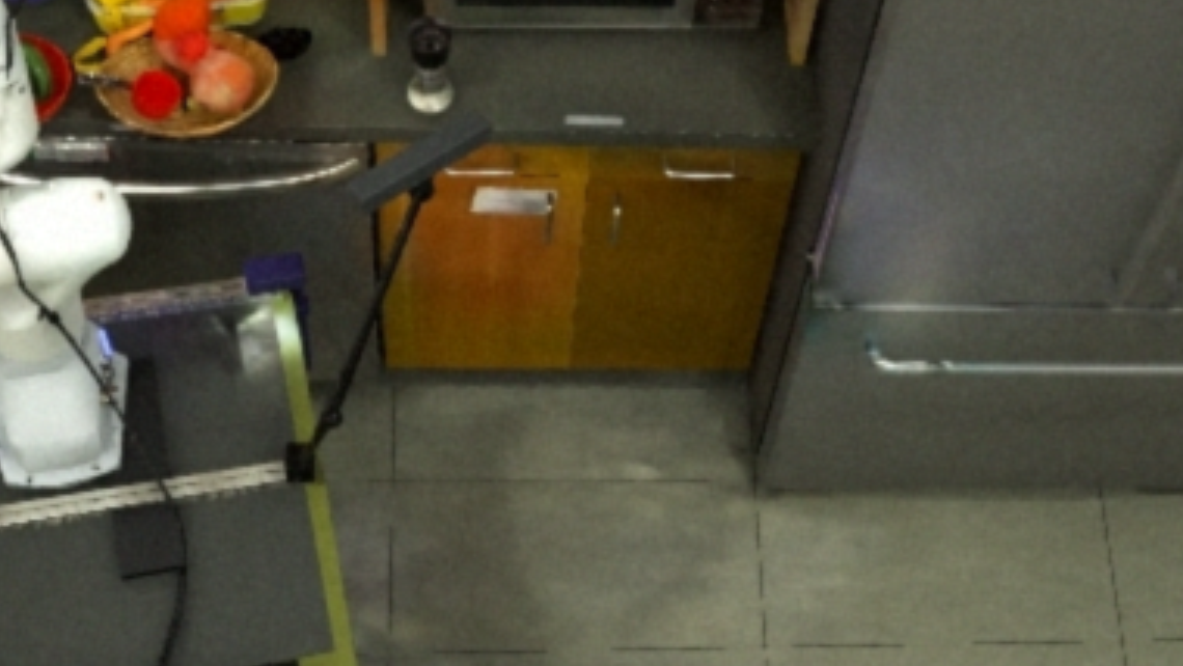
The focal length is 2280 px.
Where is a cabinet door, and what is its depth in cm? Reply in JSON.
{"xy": [711, 272], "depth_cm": 354.5}
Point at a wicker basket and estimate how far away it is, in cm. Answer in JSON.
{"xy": [197, 122], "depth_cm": 303.9}
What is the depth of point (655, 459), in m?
3.850
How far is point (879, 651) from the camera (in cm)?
373.6
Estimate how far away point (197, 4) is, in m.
3.002
